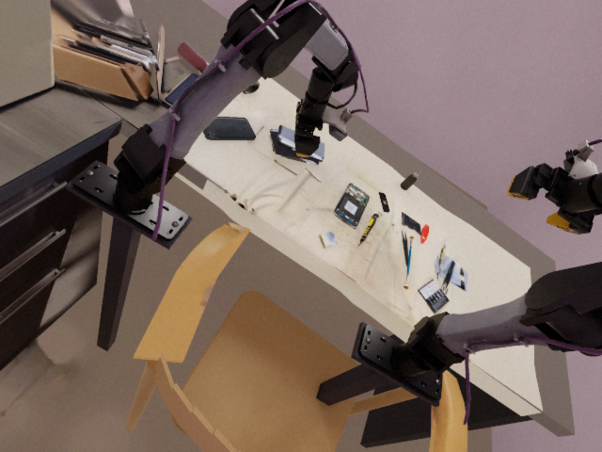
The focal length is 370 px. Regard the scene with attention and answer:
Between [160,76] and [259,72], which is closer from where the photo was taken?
[259,72]

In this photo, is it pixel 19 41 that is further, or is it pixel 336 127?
pixel 336 127

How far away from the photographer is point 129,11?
91.2cm

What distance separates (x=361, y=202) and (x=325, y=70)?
0.35 metres

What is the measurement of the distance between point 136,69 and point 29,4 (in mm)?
231

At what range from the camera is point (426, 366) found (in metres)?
0.71

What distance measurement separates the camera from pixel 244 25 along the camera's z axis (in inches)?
21.77

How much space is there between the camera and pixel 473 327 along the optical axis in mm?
595

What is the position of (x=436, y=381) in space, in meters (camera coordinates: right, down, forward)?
(0.281, 0.322, 0.775)

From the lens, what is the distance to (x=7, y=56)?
0.62m

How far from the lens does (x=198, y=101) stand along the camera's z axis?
579 millimetres

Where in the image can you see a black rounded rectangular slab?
(236, 132)

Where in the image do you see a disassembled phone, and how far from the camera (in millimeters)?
(354, 212), 966 millimeters

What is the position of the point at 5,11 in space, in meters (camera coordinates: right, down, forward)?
(-0.453, -0.327, 0.573)

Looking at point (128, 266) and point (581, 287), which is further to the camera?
point (128, 266)

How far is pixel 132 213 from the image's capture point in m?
0.67

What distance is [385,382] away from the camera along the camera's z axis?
0.81 metres

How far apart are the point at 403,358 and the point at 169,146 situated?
57.3cm

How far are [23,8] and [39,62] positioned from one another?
0.363 ft
